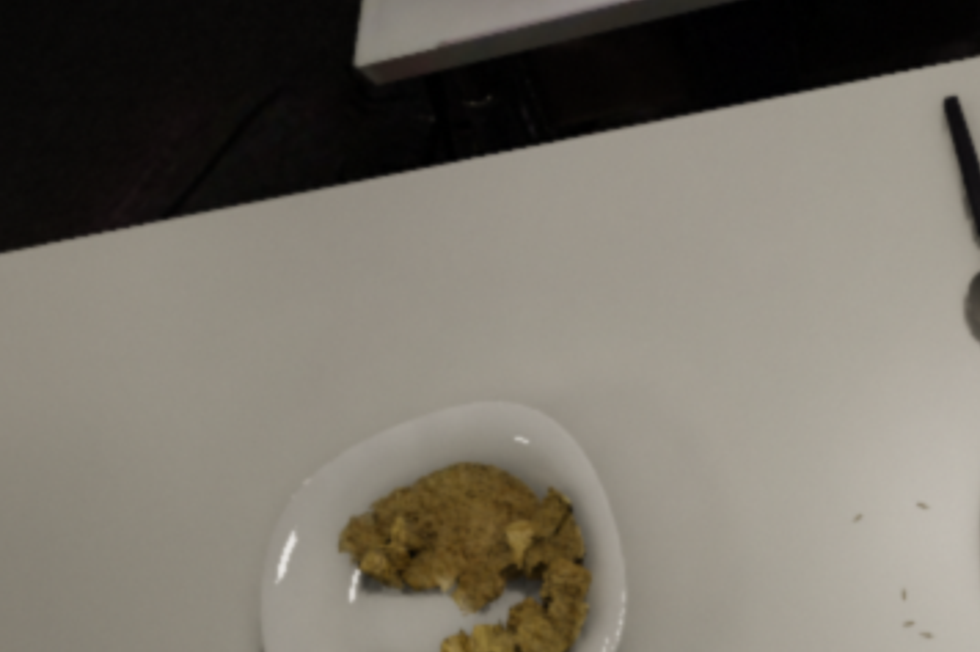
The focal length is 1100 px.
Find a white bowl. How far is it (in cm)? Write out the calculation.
Position in the image: (312, 579)
Edges: (264, 651), (618, 533)
Apparent span = sqrt((618 - 264)^2 + (651 - 533)^2) = 373 px
Physical span: about 21.2 cm
Distance from the camera = focal length * physical span / apparent span = 1100 * 21.2 / 373 = 62.5 cm
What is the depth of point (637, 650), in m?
0.595
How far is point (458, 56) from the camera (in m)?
0.890
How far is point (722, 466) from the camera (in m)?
0.635
